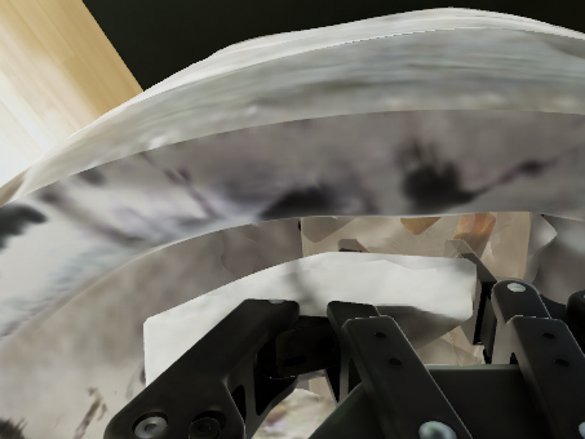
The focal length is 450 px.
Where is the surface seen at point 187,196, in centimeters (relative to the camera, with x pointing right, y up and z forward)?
(-1.6, 0.3, 6.9)

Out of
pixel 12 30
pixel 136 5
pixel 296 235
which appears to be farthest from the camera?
pixel 12 30

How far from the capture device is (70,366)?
161 mm

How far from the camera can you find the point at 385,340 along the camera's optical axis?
0.09 meters

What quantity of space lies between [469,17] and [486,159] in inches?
2.23

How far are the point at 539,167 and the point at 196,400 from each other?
0.07 metres

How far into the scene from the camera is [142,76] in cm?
35.5

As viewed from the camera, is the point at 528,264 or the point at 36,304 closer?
the point at 36,304

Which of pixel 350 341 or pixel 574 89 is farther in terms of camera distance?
pixel 350 341

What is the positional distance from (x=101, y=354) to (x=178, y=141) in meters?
0.15

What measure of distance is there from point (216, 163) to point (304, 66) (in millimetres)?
24

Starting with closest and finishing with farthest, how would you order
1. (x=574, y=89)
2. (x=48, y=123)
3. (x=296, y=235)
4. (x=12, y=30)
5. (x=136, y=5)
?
(x=574, y=89)
(x=296, y=235)
(x=136, y=5)
(x=12, y=30)
(x=48, y=123)

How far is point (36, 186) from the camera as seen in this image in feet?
0.22

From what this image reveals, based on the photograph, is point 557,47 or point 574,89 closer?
point 574,89

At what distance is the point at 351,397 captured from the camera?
0.09 metres

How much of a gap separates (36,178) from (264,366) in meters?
0.07

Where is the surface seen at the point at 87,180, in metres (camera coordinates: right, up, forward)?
(-0.029, 0.006, 0.066)

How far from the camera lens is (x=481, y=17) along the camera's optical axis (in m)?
0.10

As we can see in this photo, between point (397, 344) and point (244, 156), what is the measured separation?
54 mm

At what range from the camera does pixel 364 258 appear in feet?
0.37

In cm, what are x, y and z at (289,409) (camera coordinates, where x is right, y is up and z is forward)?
(-0.1, -7.8, 18.7)

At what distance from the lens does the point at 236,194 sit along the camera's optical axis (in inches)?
2.70

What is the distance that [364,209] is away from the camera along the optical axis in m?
0.07
